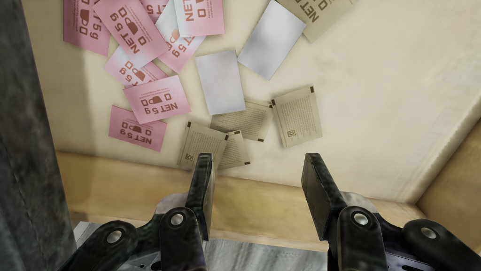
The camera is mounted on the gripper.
1. Along the tool's pointing axis, how far past the tip is the beige packet at <300, 116>?
A. 7.4 centimeters
B. 4.8 centimeters
C. 11.4 centimeters
D. 3.2 centimeters
C.
2. Is the white packet at <223, 71> within 1.7 centimeters of the gripper's line of approach?
A. Yes
B. No
B.
3. how far sideways is the spot at pixel <84, 86> from the tool tip
A. left: 16.5 centimeters
B. right: 16.5 centimeters
A.
4. How far should you strafe to line up with the pink packet at <135, 24>?
A. right: 9.9 centimeters
B. left: 9.9 centimeters
B.
